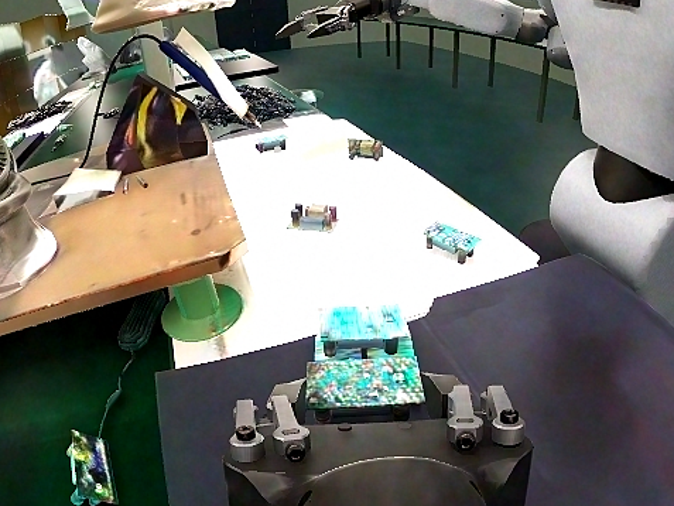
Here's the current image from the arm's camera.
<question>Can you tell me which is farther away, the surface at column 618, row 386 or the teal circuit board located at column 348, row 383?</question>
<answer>surface at column 618, row 386</answer>
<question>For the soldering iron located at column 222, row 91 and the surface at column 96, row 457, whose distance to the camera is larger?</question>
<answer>soldering iron located at column 222, row 91</answer>
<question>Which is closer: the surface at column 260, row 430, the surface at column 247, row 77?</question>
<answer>surface at column 260, row 430</answer>
